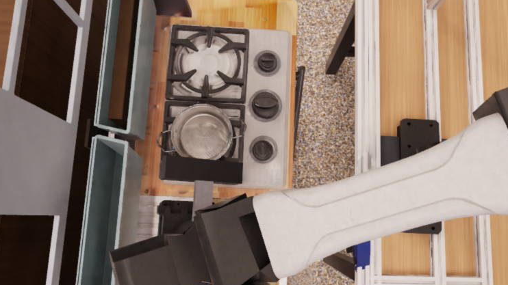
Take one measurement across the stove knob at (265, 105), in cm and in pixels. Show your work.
Physical span ≈ 4.9 cm
Edge pixels: (255, 95), (275, 115)
Span in pixels = √((275 − 255)² + (115 − 95)²) = 28 px
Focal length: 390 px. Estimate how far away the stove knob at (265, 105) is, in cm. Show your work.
Depth = focal length × physical span ÷ span in pixels = 390 × 4.9 ÷ 28 = 68.3 cm
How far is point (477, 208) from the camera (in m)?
0.25
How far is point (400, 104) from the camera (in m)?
0.73
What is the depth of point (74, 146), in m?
0.46
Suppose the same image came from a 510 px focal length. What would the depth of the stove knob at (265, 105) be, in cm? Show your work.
Depth = focal length × physical span ÷ span in pixels = 510 × 4.9 ÷ 28 = 89.2 cm
